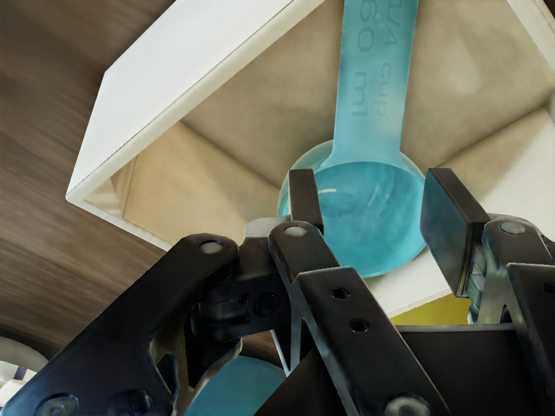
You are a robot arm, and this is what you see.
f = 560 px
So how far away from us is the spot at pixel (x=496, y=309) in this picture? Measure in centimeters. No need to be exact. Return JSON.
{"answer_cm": 11}
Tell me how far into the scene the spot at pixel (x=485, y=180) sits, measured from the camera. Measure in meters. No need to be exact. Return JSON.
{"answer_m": 0.22}
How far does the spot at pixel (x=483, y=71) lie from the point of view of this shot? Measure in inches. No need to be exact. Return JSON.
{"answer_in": 8}
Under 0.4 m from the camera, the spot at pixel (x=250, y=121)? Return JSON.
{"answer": true}
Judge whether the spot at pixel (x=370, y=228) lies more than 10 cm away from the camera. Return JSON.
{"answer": true}
